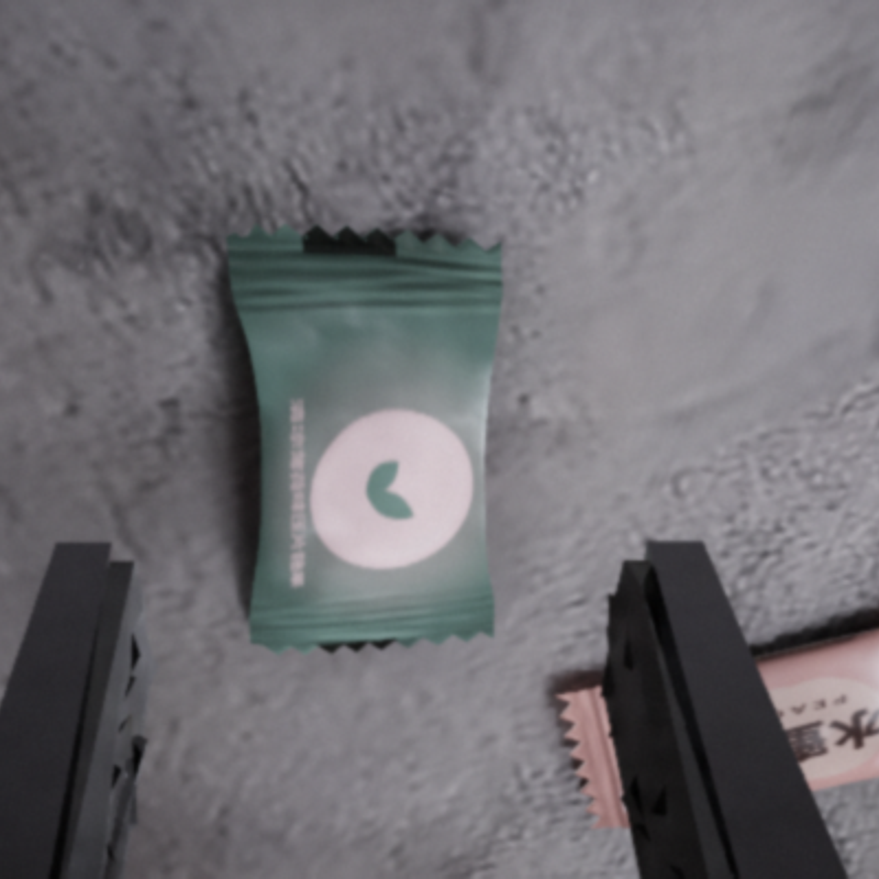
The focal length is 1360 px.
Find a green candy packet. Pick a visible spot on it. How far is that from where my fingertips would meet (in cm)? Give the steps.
Where the fingertips would meet: pixel (378, 622), depth ≈ 11.2 cm
Green candy packet: pixel (374, 363), depth ≈ 13.8 cm
Ahead = object depth - fingertip depth = 13.8 - 11.2 = 2.6 cm
Right of the fingertips ≈ 0.1 cm
Down from the fingertips ≈ -2.3 cm
Distance = sqrt(ahead^2 + right^2 + down^2) = sqrt(2.6^2 + 0.1^2 + (-2.3)^2) = 3.5 cm
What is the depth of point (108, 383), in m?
0.144
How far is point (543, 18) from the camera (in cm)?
12.8
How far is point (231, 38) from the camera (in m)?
0.129
